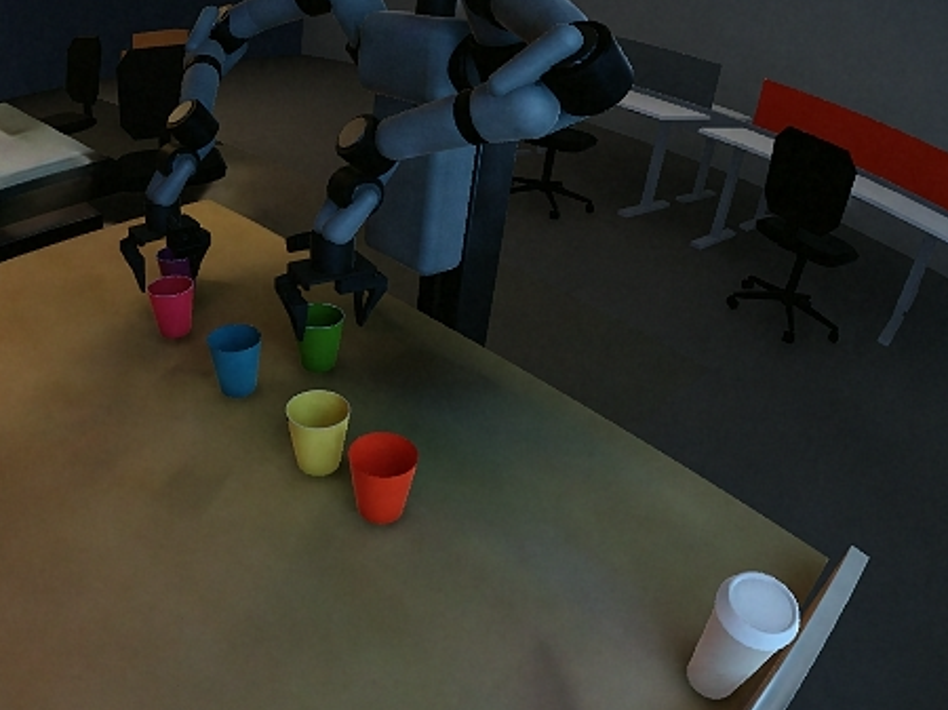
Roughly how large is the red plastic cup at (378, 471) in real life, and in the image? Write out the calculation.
Actual span ≈ 10.2 cm
Edges: (365, 518), (389, 433)
Apparent span = √((389 - 365)² + (518 - 433)²) = 88 px
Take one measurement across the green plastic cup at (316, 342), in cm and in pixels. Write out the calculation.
Actual span ≈ 10.7 cm
Edges: (311, 370), (325, 303)
Apparent span = √((325 - 311)² + (370 - 303)²) = 68 px
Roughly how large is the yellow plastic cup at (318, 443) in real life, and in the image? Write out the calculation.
Actual span ≈ 10.6 cm
Edges: (318, 390), (318, 475)
Apparent span = 475 - 390 = 85 px
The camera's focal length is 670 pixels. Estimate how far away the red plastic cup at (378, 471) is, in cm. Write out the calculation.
Distance = focal length · actual span / apparent span = 670 · 10.2 / 88 = 77.7 cm
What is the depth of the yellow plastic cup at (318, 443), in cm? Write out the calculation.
Distance = focal length · actual span / apparent span = 670 · 10.6 / 85 = 83.6 cm
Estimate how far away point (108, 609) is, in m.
0.627
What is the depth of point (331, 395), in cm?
82.3
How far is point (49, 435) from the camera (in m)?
0.820
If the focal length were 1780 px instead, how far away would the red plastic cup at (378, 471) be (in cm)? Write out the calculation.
Distance = focal length · actual span / apparent span = 1780 · 10.2 / 88 = 206.3 cm
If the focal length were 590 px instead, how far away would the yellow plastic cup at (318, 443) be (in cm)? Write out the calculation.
Distance = focal length · actual span / apparent span = 590 · 10.6 / 85 = 73.6 cm
